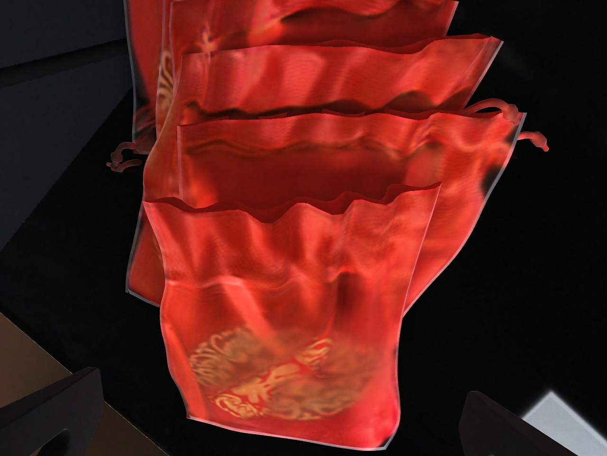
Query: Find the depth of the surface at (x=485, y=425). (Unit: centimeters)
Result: 9.3
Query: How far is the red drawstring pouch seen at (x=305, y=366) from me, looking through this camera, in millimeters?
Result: 153
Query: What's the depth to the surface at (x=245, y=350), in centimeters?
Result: 15.1
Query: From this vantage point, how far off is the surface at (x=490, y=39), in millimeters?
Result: 119
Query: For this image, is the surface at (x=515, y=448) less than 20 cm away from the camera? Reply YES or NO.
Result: YES
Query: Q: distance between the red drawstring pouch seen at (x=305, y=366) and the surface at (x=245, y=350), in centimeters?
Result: 2.5
